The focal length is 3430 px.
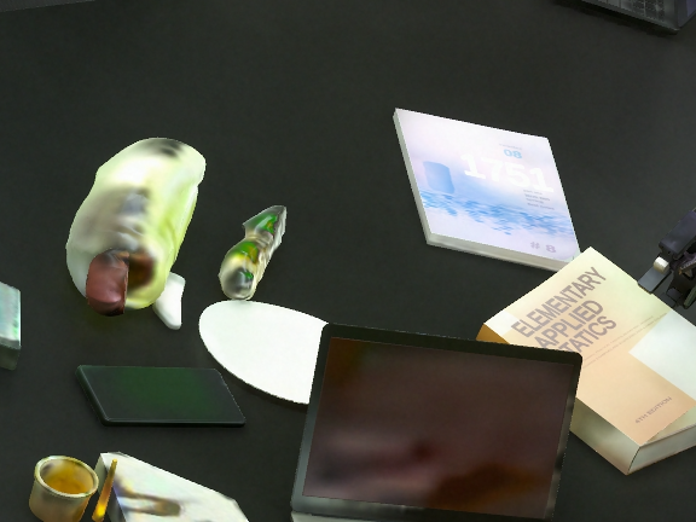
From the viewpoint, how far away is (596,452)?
154.54 inches

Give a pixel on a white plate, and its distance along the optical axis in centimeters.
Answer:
(230, 336), 388.0 centimeters

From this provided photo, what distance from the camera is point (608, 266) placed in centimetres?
406.7

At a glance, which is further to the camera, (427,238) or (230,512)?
(427,238)

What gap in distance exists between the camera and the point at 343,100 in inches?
173.53

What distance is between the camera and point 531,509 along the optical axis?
3.727 m

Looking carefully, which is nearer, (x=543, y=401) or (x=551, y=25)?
(x=543, y=401)

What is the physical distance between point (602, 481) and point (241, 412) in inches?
17.00

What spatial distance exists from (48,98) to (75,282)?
408mm

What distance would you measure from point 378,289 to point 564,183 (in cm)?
44.6

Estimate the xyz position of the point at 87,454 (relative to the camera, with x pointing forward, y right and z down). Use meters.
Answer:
(3.617, -0.274, 0.204)

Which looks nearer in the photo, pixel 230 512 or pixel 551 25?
pixel 230 512

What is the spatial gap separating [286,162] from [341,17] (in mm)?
413

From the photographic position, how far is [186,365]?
3.810 m

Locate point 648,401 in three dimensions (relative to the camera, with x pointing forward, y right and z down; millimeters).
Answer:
(3927, 343, 161)

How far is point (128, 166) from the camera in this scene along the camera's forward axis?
390.9cm

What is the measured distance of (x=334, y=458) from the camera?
3.633 meters

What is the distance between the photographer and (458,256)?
164.65 inches
